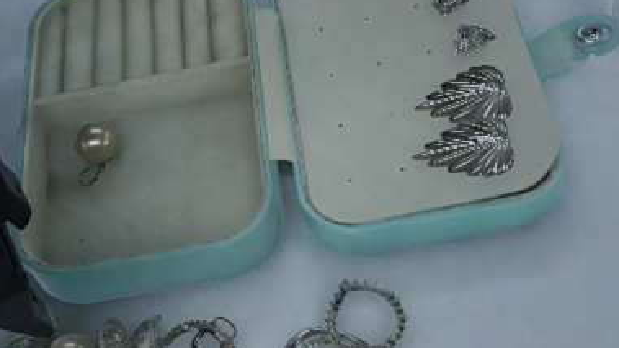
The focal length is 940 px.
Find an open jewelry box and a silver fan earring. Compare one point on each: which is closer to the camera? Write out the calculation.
Open jewelry box: at (151, 26), depth ~ 44.1 cm
Silver fan earring: at (469, 149), depth ~ 36.4 cm
Compare the depths: 36.4 < 44.1
Answer: silver fan earring
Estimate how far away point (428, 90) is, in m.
0.388
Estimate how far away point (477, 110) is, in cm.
37.4
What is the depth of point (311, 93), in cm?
40.2
